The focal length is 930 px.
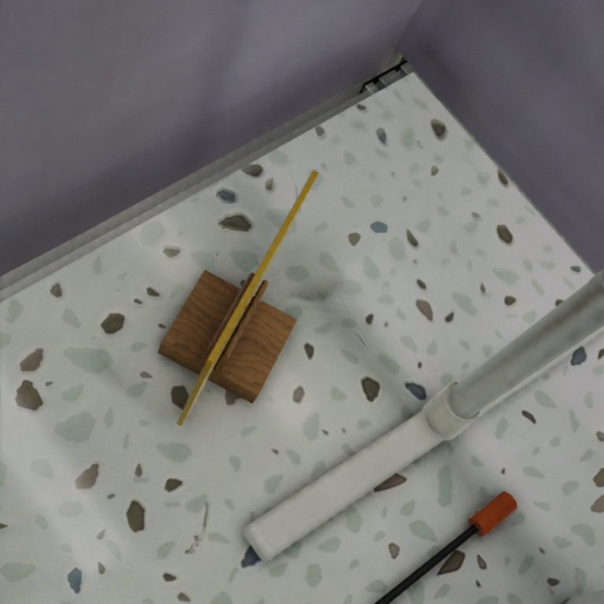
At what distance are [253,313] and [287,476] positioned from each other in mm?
124

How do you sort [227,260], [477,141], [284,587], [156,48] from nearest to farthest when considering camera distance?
[156,48] → [284,587] → [227,260] → [477,141]

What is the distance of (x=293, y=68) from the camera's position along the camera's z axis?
780mm

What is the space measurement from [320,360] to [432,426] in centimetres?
10.0

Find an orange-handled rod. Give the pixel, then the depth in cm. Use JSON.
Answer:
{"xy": [491, 513], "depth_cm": 68.8}

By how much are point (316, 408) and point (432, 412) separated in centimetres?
8.8

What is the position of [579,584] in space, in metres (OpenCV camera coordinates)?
(0.209, 0.213, 0.701)

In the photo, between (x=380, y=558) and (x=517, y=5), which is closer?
(x=380, y=558)

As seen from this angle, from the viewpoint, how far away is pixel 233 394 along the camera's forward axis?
69.2 centimetres

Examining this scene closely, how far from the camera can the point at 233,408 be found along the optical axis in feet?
2.254

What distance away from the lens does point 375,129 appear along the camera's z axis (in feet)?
2.727

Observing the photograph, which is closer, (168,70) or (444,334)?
(168,70)

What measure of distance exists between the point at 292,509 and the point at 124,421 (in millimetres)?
135

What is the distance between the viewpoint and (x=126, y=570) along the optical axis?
0.620 m

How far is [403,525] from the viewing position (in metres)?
0.684

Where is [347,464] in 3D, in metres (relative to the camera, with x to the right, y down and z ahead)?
(0.033, 0.117, 0.670)

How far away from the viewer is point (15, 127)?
0.571 meters

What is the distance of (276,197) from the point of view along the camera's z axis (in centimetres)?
77.4
